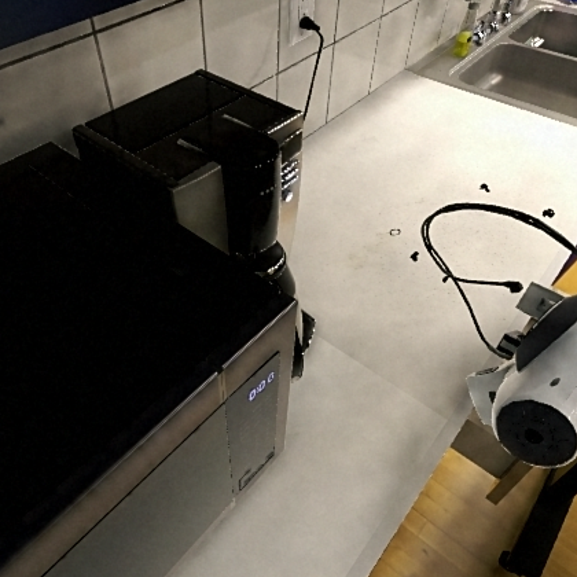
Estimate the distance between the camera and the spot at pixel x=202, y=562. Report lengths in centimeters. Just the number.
60.6
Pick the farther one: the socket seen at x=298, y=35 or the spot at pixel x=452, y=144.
spot at pixel x=452, y=144
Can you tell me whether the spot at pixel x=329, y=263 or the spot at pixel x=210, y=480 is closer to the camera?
spot at pixel x=210, y=480
